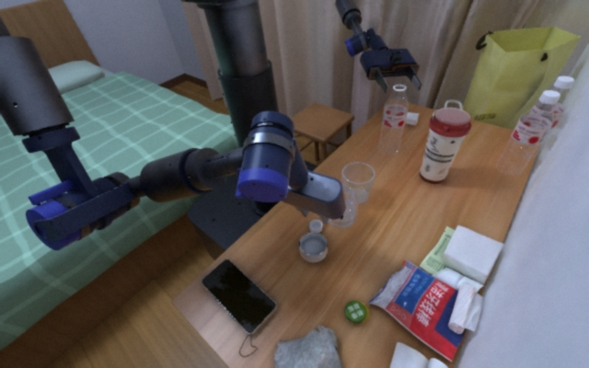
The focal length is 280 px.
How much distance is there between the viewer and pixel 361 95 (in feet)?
5.385

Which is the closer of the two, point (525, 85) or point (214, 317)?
point (214, 317)

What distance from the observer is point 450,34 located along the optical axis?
1162mm

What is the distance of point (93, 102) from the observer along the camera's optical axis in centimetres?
184.9

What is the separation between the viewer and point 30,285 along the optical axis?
976mm

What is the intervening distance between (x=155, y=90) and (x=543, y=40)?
1.992 metres

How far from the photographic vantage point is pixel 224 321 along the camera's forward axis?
545mm

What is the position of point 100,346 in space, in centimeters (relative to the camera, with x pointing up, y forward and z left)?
(-71.5, 124.9, 85.2)

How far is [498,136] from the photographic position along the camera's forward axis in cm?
86.4

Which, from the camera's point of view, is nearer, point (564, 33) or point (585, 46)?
point (564, 33)

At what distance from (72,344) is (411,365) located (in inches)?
58.22

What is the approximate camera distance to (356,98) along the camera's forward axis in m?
1.718

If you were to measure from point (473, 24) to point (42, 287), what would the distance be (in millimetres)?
1867

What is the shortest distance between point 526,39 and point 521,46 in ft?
0.077

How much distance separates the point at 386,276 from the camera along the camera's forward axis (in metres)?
0.580

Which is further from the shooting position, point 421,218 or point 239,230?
point 239,230

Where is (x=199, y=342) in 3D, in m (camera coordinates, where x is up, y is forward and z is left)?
(-0.684, 1.222, 0.410)
